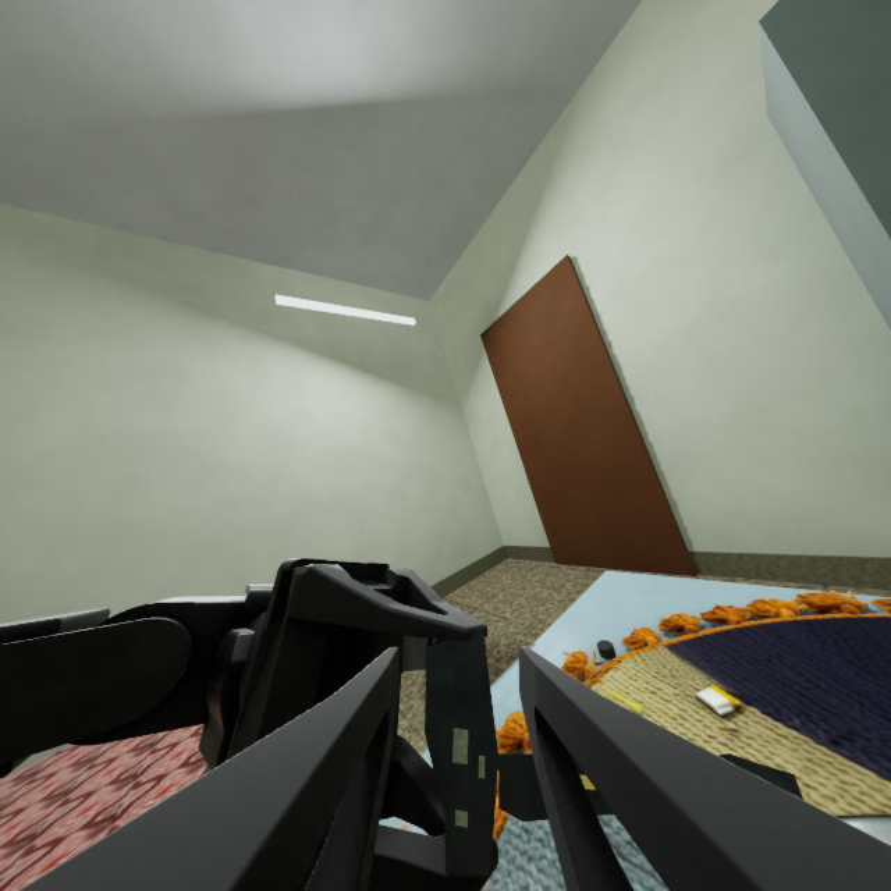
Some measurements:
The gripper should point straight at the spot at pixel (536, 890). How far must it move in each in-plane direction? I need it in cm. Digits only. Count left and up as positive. -4.3, -16.0
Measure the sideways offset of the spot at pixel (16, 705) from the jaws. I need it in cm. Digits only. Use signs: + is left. 18.5
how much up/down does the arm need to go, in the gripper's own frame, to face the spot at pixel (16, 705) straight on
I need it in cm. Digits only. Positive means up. -3.9
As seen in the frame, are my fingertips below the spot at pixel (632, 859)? no
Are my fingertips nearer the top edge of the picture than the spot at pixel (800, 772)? yes
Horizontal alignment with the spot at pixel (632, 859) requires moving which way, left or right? right
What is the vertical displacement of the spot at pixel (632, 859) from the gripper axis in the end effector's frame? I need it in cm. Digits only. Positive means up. -14.5
